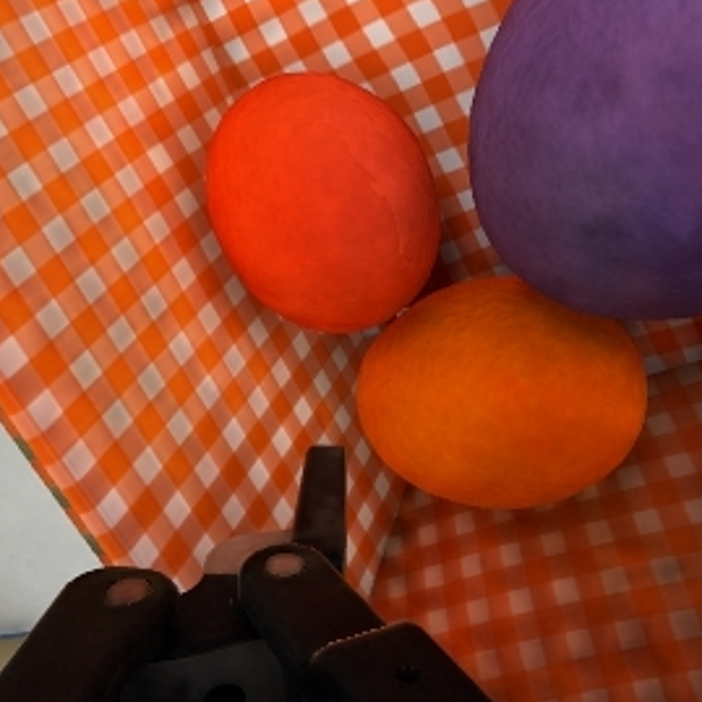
### For a two-finger grasp, how wide is the red orange toy at <353, 244>? Answer in mm.
43

### Camera distance of the yellow-orange oval toy at <572, 384>? Answer in mm.
175

### In this picture, how far from the camera is the red orange toy at <353, 244>? Answer in mm.
170

